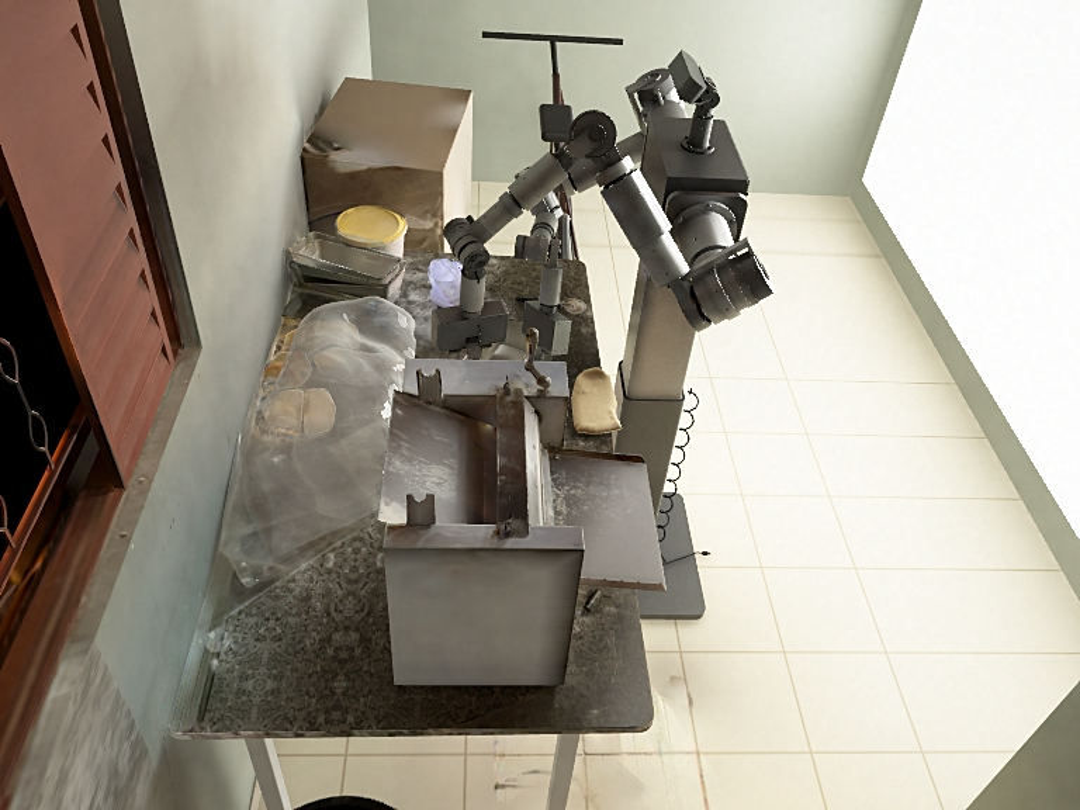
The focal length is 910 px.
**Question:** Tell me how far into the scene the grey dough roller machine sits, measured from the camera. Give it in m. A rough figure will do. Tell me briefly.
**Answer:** Roughly 1.5 m.

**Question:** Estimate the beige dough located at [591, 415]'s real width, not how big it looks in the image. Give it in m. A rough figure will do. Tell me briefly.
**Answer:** 0.1 m or so.

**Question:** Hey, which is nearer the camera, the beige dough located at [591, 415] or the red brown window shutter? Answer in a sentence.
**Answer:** Pretty sure it's the red brown window shutter.

